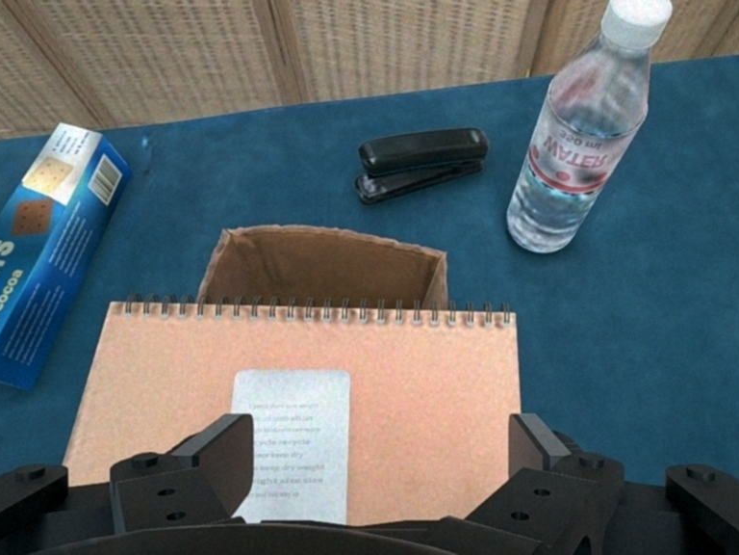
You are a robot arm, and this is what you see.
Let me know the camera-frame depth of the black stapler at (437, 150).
444 mm.
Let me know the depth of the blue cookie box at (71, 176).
448 mm.
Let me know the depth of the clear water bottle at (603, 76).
282 mm.
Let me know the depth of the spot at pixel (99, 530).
100 mm.
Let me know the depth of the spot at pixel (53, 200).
439 mm.
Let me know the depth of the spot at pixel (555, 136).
324 mm.
